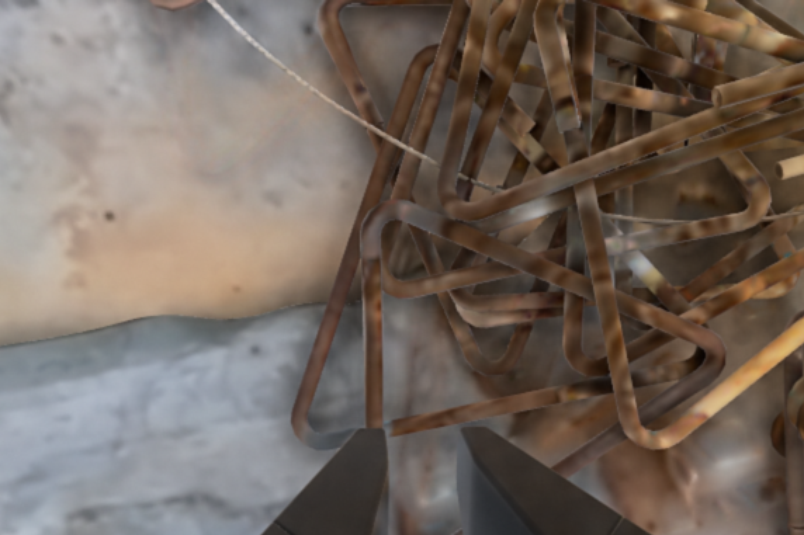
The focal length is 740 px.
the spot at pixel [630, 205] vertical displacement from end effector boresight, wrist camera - 1.5 cm up
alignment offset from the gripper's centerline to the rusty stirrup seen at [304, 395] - 2.6 cm left; 4.0 cm down
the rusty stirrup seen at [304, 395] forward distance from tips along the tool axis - 10.5 cm
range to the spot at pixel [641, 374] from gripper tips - 12.6 cm
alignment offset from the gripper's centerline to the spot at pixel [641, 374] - 7.4 cm right; 3.0 cm down
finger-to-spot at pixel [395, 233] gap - 10.5 cm
